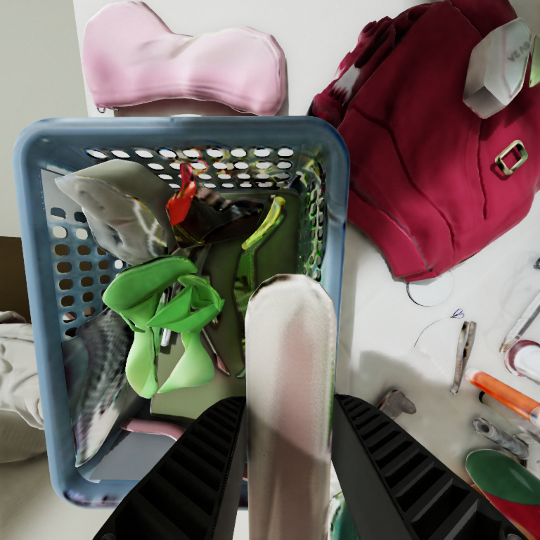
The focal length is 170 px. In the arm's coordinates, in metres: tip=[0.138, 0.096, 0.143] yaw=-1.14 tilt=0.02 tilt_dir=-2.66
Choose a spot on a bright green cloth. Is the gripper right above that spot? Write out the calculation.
Bright green cloth: pixel (133, 283)
Spot straight below the gripper: (277, 323)
Error right in the image ≈ -0.112 m
Error up in the image ≈ 0.046 m
Image right, in the arm's axes = (cos(yaw), sin(yaw)) = (cos(-1.14), sin(-1.14)) = (0.418, -0.909)
Image up, in the arm's axes = (-sin(yaw), cos(yaw)) = (0.909, 0.418)
Move = error right × image right + error up × image up = -0.112 × (0.418, -0.909) + 0.046 × (0.909, 0.418) = (-0.005, 0.121) m
Target = tip + move = (0.138, 0.096) + (-0.005, 0.121) = (0.133, 0.217) m
Distance to move = √((-0.005)² + 0.121²) = 0.121 m
Lined up (within 0.02 m)? 0.121 ≥ 0.02, so no
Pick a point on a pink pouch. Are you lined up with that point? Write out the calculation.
Pink pouch: pixel (249, 59)
Spot straight below the gripper: (277, 323)
Error right in the image ≈ -0.026 m
Error up in the image ≈ 0.239 m
Image right, in the arm's axes = (cos(yaw), sin(yaw)) = (cos(-1.14), sin(-1.14)) = (0.418, -0.909)
Image up, in the arm's axes = (-sin(yaw), cos(yaw)) = (0.909, 0.418)
Move = error right × image right + error up × image up = -0.026 × (0.418, -0.909) + 0.239 × (0.909, 0.418) = (0.206, 0.124) m
Target = tip + move = (0.138, 0.096) + (0.206, 0.124) = (0.344, 0.220) m
Distance to move = √(0.206² + 0.124²) = 0.240 m
Lined up (within 0.02 m)? 0.240 ≥ 0.02, so no
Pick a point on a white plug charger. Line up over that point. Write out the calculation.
White plug charger: pixel (497, 53)
Spot straight below the gripper: (277, 323)
Error right in the image ≈ 0.152 m
Error up in the image ≈ 0.208 m
Image right, in the arm's axes = (cos(yaw), sin(yaw)) = (cos(-1.14), sin(-1.14)) = (0.418, -0.909)
Image up, in the arm's axes = (-sin(yaw), cos(yaw)) = (0.909, 0.418)
Move = error right × image right + error up × image up = 0.152 × (0.418, -0.909) + 0.208 × (0.909, 0.418) = (0.253, -0.051) m
Target = tip + move = (0.138, 0.096) + (0.253, -0.051) = (0.391, 0.045) m
Distance to move = √(0.253² + (-0.051)²) = 0.258 m
Lined up to begin with (within 0.02 m)? 0.258 ≥ 0.02, so no
